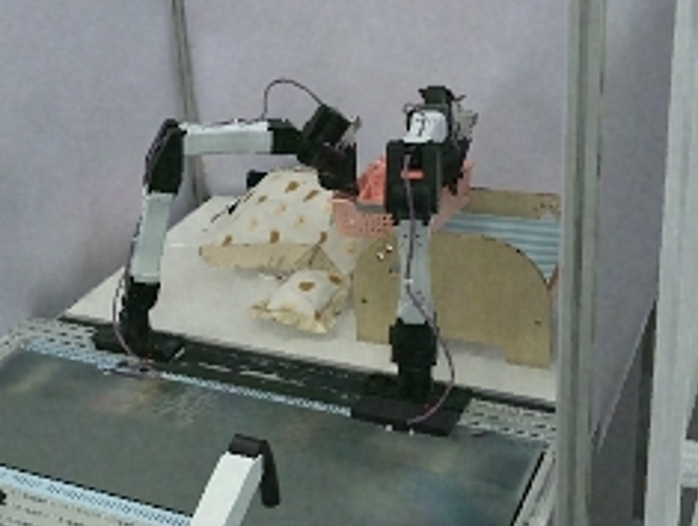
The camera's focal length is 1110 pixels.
(1) What's the range from the camera to the small white bear print pillow near <325, 298>? I need it in meters. Return JSON.
Solution: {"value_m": 2.36}
(2) What's the range from the camera to the spot at pixel <170, 316>? I need it in meters. Return JSON.
Solution: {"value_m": 2.43}
(3) What's the range from the camera to the spot at pixel <524, 340>? I need it in meters. Return JSON.
Solution: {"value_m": 2.15}
(4) What's the range from the camera to the spot at pixel <586, 289>? I need it in meters. Return JSON.
Solution: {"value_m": 1.55}
